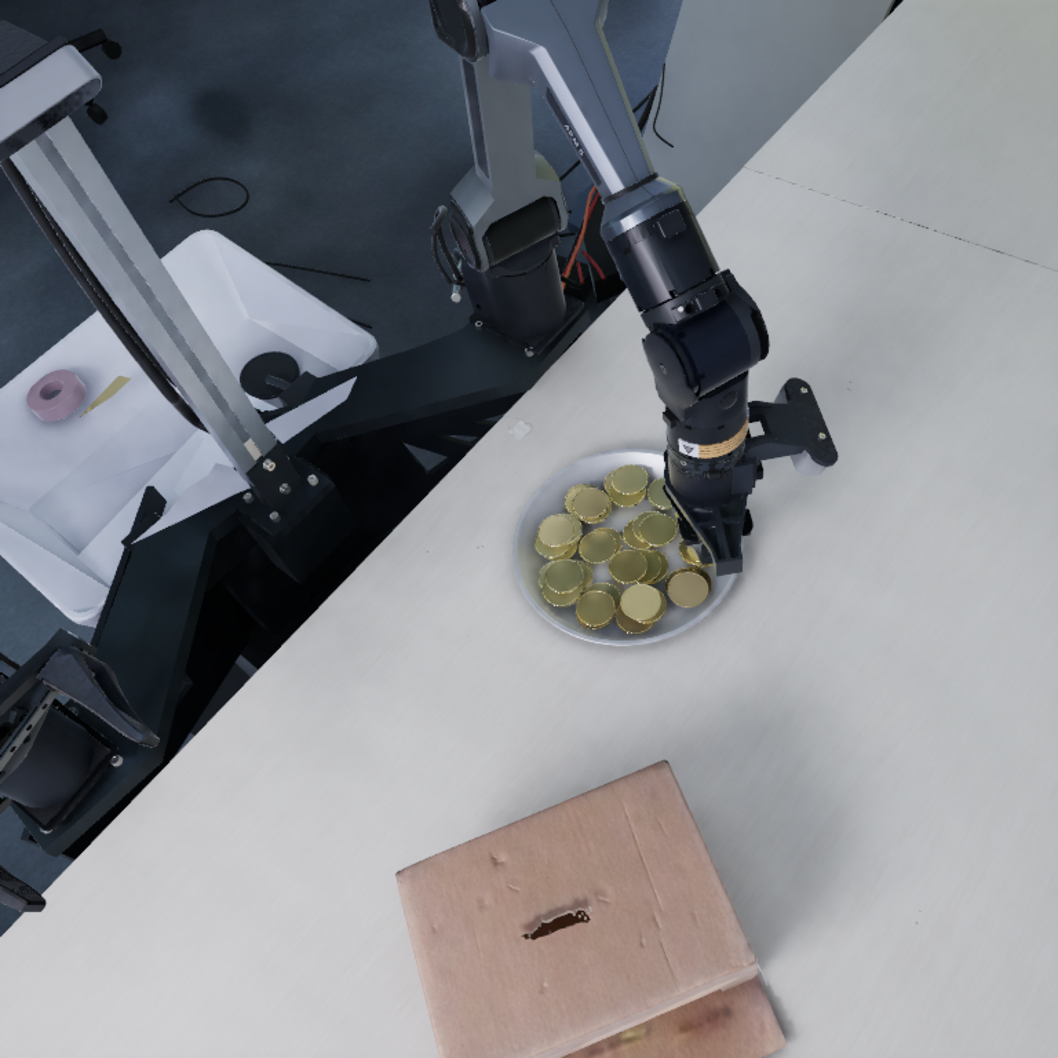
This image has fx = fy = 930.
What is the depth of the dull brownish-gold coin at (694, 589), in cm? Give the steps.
Physical size ~ 3.4 cm
Edge pixels: (668, 589), (709, 589)
Apparent size = 709 - 668 = 41 px
Depth = focal length * physical size / apparent size = 930 * 3.4 / 41 = 77.1 cm
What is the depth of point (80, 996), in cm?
70.4
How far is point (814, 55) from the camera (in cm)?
172.6
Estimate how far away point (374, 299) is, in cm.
218.9
